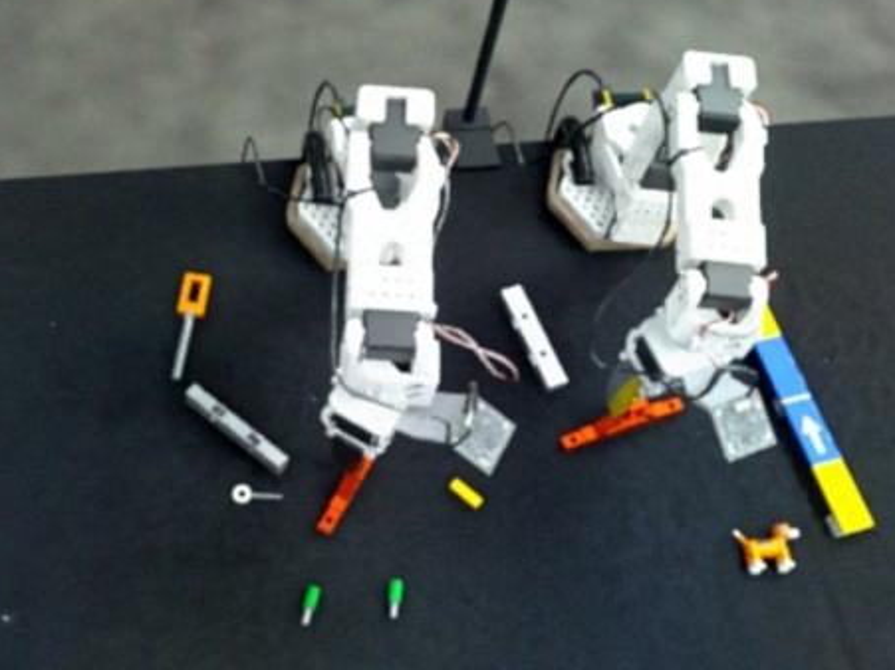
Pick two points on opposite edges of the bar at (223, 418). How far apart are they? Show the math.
True span ≈ 9.8 cm
Opposite edges: (188, 390), (284, 467)
Span in pixels = √((284 − 188)² + (467 − 390)²) = 123 px
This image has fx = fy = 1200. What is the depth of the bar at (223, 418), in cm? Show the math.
Depth = focal length × true span ÷ span in pixels = 1200 × 9.8 ÷ 123 = 95.6 cm
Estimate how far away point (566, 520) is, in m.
0.944
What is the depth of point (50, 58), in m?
2.046
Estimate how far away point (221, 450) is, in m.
0.940
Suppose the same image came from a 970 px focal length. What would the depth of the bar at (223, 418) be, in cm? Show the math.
Depth = focal length × true span ÷ span in pixels = 970 × 9.8 ÷ 123 = 77.3 cm
